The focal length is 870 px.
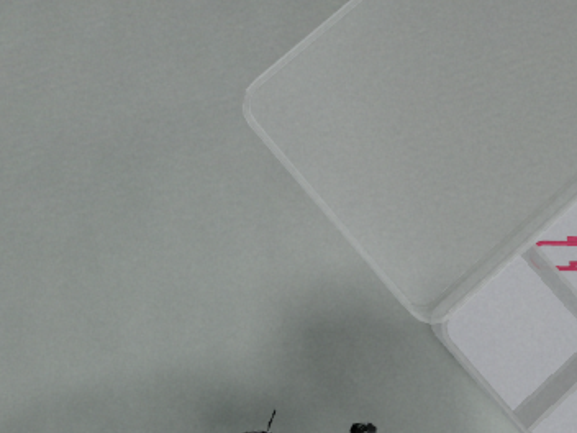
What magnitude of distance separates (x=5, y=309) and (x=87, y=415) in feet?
0.10

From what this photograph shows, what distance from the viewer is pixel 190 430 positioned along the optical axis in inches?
7.68

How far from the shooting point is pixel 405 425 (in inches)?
7.63

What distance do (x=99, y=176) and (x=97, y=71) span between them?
0.02 metres

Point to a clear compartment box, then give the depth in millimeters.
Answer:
[545,94], 181 millimeters

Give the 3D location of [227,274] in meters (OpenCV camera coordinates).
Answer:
(-0.014, 0.013, 0.196)

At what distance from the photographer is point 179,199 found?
197mm

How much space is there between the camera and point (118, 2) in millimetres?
200

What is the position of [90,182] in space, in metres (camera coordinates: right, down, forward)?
(-0.044, -0.008, 0.198)

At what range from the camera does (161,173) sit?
19.8 cm

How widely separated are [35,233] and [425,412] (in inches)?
3.73

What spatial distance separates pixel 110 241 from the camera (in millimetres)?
197

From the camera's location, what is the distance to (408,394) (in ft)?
0.64

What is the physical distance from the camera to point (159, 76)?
199mm
